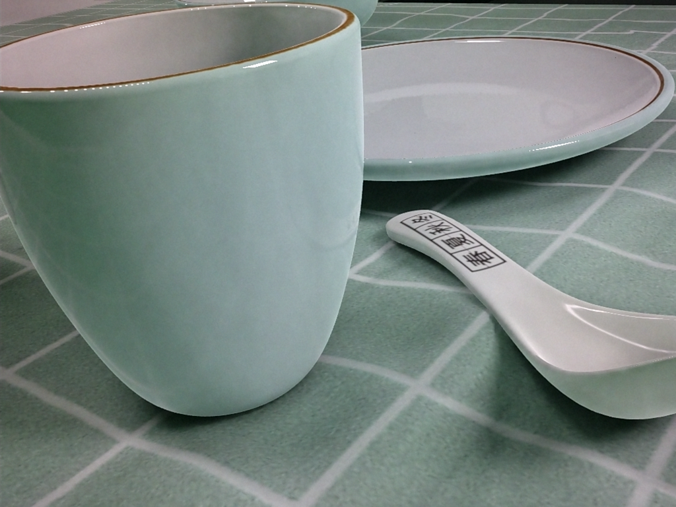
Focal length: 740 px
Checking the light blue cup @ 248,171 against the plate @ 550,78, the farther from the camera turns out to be the plate.
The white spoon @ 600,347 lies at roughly 158 mm from the camera.
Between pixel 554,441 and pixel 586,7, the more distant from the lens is pixel 586,7.
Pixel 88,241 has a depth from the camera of 119 mm.
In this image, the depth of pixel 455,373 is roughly 154 mm.
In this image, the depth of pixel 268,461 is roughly 136 mm.
